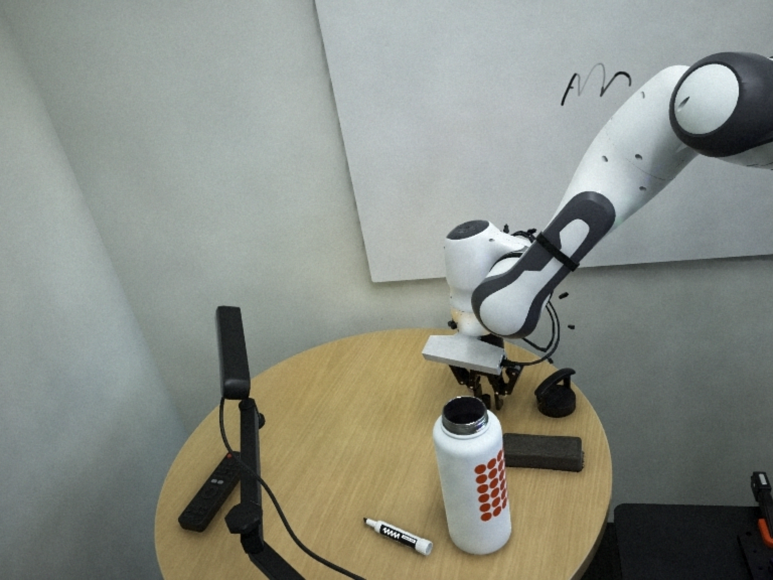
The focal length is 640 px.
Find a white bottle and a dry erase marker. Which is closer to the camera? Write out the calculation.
White bottle: at (474, 441), depth ≈ 80.4 cm
Dry erase marker: at (383, 528), depth ≈ 94.5 cm
Depths: 80.4 < 94.5
Answer: white bottle
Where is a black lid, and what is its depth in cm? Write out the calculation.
Pixel: (551, 406)
Edges: (555, 371), (555, 417)
Size in pixels = 417 - 371 = 46 px
Actual size ≈ 8.0 cm
Depth = focal length * actual size / size in pixels = 640 * 8.0 / 46 = 111.3 cm
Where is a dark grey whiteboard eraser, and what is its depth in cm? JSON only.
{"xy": [535, 452], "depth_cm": 101.3}
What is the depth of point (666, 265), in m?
1.283
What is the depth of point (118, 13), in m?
1.185
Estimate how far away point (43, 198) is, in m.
1.283
